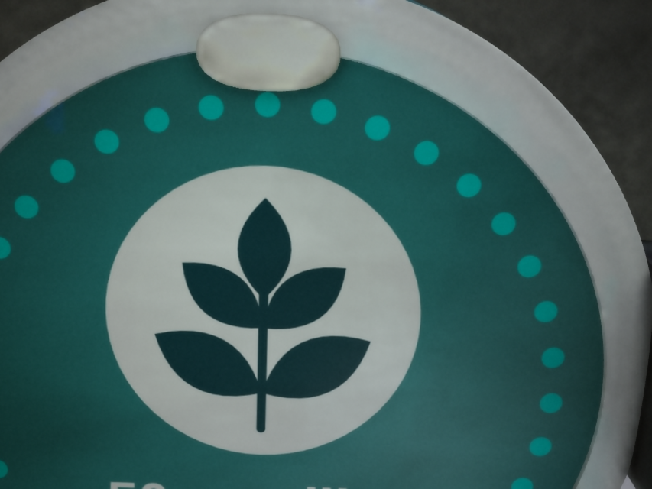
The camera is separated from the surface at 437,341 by 8.5 centimeters.
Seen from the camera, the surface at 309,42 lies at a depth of 7.5 centimeters.
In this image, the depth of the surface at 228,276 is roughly 8.3 centimeters.
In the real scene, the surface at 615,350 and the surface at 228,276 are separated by 3.8 centimeters, point to point.
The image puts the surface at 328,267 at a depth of 8.3 centimeters.
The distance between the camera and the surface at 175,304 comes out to 8.4 centimeters.
